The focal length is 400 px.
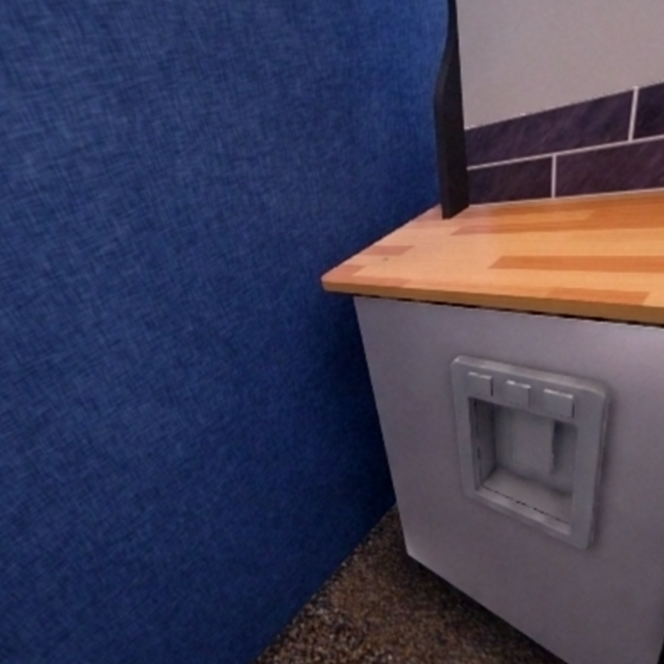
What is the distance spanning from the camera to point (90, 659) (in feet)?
1.195

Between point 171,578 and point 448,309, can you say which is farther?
point 171,578

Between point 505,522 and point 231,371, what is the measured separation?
13.82 inches

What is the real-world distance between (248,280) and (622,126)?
39.5 cm

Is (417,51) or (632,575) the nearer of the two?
(632,575)

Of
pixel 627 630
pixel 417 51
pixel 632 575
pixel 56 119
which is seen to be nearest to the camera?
pixel 56 119

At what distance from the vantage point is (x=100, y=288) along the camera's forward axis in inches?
12.96

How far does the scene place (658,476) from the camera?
1.148 feet

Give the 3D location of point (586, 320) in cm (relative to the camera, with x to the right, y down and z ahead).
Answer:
(16.9, -0.5, 32.7)

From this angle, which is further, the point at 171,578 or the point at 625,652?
the point at 625,652

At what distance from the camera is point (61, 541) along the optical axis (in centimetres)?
32.8

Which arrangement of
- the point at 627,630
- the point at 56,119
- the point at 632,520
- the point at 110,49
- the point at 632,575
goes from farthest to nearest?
the point at 627,630 > the point at 632,575 > the point at 632,520 > the point at 110,49 > the point at 56,119

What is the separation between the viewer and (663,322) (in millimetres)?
295

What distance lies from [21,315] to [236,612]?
47.9 cm

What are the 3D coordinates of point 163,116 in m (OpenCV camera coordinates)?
(-0.161, -0.195, 0.354)

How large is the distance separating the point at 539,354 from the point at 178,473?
0.366 meters

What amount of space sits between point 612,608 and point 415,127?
619 millimetres

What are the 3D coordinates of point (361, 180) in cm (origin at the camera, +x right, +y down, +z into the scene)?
(2.4, -19.8, 56.6)

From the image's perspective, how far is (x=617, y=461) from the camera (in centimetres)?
36.4

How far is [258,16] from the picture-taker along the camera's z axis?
41.4cm

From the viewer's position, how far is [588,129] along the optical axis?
1.590 ft

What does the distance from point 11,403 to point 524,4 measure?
2.018 feet

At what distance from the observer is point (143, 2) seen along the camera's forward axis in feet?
1.080
